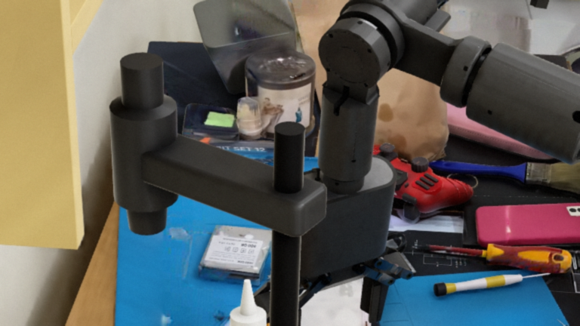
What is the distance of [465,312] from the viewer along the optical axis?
141.6 centimetres

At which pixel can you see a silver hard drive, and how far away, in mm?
(234,250), 1496 mm

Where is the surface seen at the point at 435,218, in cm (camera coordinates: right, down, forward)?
(18.0, 6.9, 159.4)

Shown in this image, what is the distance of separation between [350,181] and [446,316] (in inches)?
14.25

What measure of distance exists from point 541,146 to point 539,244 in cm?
56.6

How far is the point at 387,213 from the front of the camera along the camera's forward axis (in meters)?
1.150

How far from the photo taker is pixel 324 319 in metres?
1.369

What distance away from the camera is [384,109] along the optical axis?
1721mm

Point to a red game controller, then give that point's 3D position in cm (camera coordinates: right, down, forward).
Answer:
(418, 174), at (15.9, 1.4, 159.3)

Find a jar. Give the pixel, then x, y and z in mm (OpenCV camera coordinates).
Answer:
(295, 79), at (8, -111, 1723)

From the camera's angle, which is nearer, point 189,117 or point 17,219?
point 17,219

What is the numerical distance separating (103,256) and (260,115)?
352mm

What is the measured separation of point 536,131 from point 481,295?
497 mm

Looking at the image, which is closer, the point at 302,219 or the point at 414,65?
the point at 302,219

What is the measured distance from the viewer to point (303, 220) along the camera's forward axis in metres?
0.857

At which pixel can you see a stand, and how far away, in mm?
(147,132), 903 mm

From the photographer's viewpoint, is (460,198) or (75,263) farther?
(75,263)

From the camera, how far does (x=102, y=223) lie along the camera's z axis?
193.4 centimetres

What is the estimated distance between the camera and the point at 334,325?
135.8cm

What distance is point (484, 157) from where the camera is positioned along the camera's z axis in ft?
5.696

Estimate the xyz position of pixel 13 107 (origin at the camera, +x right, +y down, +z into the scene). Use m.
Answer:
(-0.157, -0.032, 0.735)
